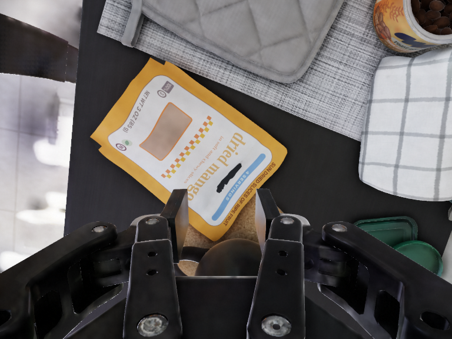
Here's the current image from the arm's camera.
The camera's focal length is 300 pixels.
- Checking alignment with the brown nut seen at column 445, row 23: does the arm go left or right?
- Right
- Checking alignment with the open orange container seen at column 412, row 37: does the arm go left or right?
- Right
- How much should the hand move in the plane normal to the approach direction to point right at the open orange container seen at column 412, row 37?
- 7.3 inches right, then 4.1 inches up
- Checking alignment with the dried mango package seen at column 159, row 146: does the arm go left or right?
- Left
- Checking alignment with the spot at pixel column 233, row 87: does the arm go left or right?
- Right
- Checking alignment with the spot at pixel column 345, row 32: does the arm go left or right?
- Right
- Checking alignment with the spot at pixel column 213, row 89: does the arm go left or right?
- Left
